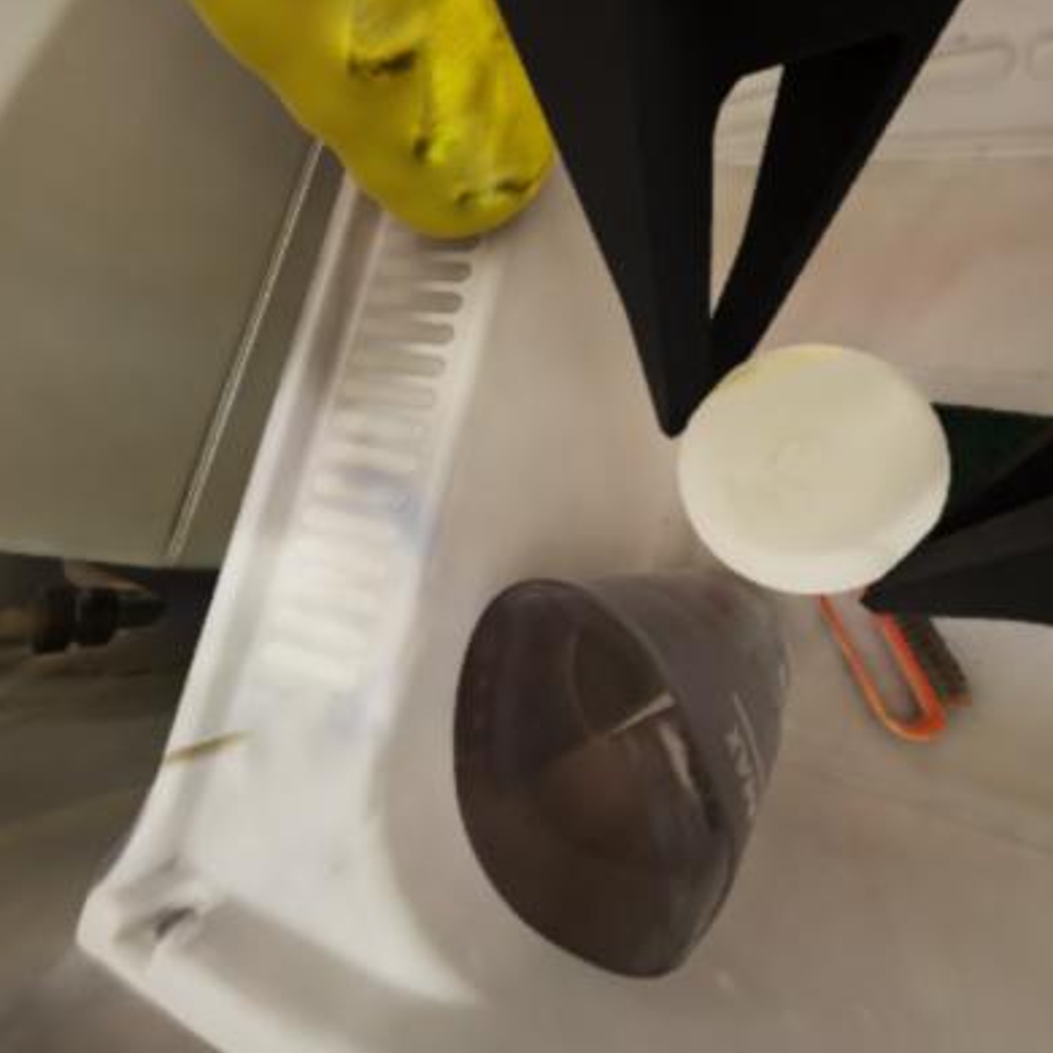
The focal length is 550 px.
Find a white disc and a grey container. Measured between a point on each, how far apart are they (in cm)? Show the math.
White disc: at (765, 492), depth ≈ 9.7 cm
Grey container: at (616, 679), depth ≈ 23.6 cm
Gap across the image ≈ 8.7 cm
Depth gap = 23.6 - 9.7 = 13.9 cm
Total distance = √(gap across the image² + depth gap²) = √(8.7² + 13.9²) = 16.4 cm
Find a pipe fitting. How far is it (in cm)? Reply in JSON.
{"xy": [76, 619], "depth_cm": 25.4}
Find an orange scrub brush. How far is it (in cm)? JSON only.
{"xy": [930, 652], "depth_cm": 30.1}
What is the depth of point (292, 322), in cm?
29.3
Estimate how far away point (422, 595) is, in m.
0.16
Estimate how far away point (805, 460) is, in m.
0.09
